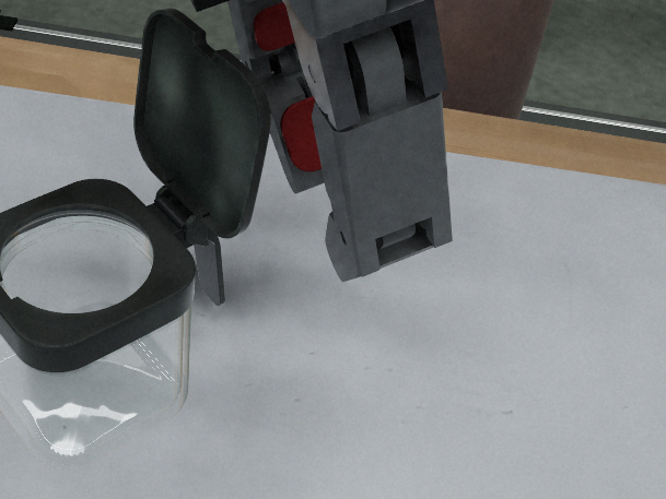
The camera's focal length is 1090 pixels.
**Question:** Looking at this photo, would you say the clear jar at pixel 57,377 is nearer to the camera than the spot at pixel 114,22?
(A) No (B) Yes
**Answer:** B

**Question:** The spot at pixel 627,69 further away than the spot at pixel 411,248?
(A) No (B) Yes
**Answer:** B

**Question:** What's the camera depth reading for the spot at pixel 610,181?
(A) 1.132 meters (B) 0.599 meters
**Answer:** B

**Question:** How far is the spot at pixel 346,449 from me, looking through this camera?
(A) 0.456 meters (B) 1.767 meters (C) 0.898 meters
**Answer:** A

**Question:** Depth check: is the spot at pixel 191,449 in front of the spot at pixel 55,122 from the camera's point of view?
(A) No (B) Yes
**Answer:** B

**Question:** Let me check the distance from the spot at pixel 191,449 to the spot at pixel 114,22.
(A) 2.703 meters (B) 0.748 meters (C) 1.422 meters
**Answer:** C

